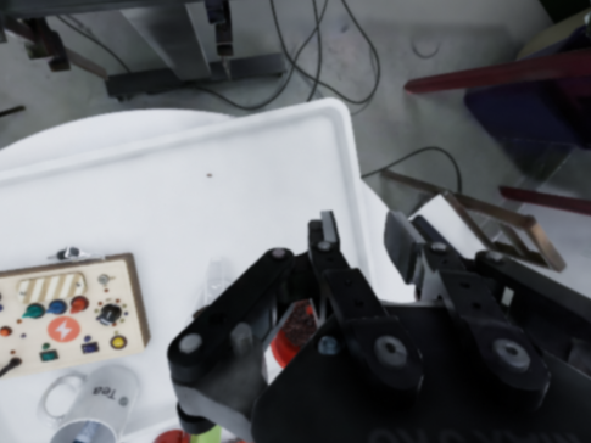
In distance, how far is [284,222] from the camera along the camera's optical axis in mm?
482

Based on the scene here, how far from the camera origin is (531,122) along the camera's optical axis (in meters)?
1.067

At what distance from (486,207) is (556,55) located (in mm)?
397

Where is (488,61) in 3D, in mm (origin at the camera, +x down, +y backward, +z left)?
(-700, -1238, -831)

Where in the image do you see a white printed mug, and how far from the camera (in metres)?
(95, 397), 0.430 metres

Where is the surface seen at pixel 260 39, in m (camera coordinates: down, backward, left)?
(-0.684, -1.042, 0.133)

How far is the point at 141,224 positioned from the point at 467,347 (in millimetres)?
454

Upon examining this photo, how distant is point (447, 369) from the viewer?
0.075 metres

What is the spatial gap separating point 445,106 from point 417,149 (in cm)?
21.7

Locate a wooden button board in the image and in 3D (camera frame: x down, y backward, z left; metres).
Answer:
[110,293], at (0.100, -0.427, 0.264)

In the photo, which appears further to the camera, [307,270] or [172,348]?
[307,270]

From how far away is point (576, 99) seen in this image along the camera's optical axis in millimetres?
1103

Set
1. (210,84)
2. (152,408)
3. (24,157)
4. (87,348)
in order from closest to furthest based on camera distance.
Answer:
(24,157) < (87,348) < (152,408) < (210,84)

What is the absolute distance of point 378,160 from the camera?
49.65 inches

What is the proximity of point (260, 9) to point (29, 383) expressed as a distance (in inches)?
47.09

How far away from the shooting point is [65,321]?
42.5 centimetres

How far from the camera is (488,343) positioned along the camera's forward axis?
7.0cm

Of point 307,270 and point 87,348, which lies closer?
point 307,270

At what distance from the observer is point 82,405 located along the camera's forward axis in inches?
16.40
